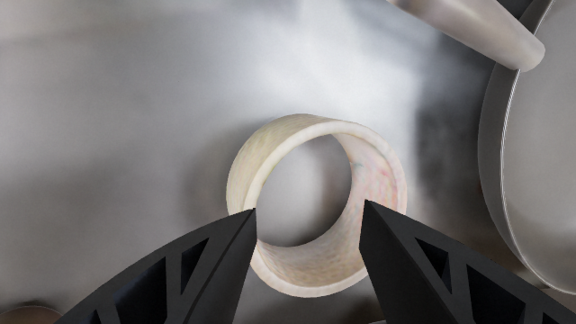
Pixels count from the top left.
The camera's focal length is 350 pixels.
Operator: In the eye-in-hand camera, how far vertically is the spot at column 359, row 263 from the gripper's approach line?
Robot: Down by 80 millimeters
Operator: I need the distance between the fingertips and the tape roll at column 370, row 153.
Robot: 108 millimeters
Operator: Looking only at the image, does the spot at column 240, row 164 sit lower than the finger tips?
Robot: No
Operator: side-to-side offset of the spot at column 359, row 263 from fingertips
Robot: Right by 33 millimeters
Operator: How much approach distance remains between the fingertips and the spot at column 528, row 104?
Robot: 171 millimeters
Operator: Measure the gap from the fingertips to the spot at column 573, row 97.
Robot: 284 millimeters
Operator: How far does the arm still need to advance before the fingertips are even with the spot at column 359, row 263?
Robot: 70 millimeters
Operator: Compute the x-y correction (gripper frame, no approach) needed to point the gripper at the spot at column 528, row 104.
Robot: Right by 168 millimeters, then down by 24 millimeters
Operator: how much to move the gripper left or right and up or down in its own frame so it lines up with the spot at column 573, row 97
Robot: Right by 212 millimeters, then down by 24 millimeters
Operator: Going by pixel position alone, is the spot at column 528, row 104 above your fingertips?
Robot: Yes
